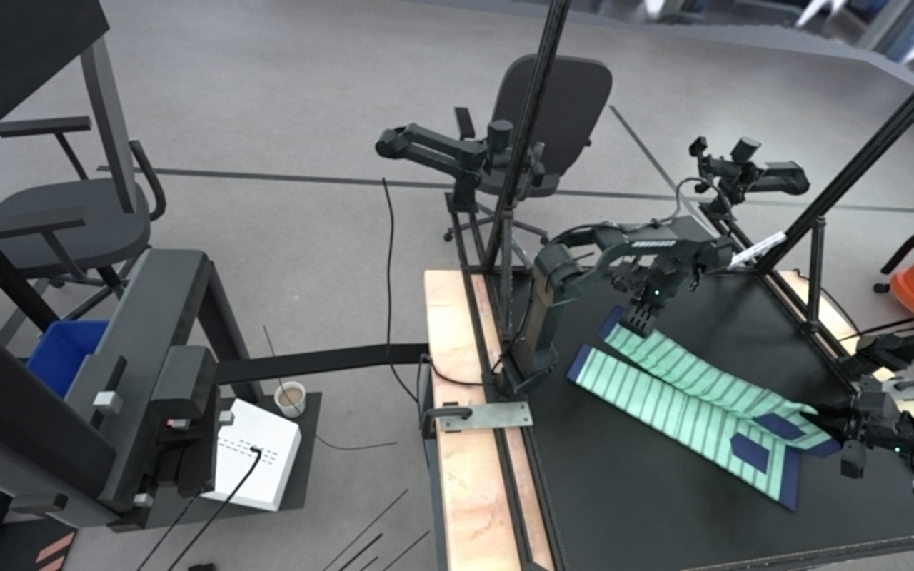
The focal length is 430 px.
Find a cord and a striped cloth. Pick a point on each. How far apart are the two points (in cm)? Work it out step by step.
Cord: at (393, 223), depth ~ 90.2 cm
Striped cloth: at (727, 412), depth ~ 97.0 cm
Offset across the image ~ 85.9 cm
Depth offset = 97.0 - 90.2 = 6.8 cm
Total distance = sqrt(offset across the image**2 + depth offset**2) = sqrt(85.9**2 + 6.8**2) = 86.2 cm
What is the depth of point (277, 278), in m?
2.127
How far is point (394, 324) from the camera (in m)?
2.037
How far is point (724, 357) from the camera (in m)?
1.087
